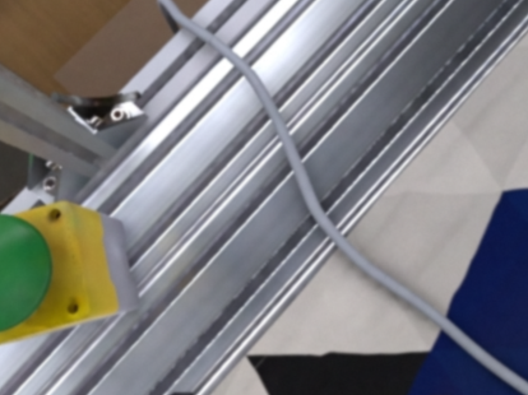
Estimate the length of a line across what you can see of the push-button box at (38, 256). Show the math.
Actual span ≈ 7.0 cm
Edge pixels: (29, 210), (55, 331)
Span in pixels = sqrt((55 - 29)^2 + (331 - 210)^2) = 124 px
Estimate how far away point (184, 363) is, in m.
0.281
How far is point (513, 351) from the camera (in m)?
0.262
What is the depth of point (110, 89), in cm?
109.5
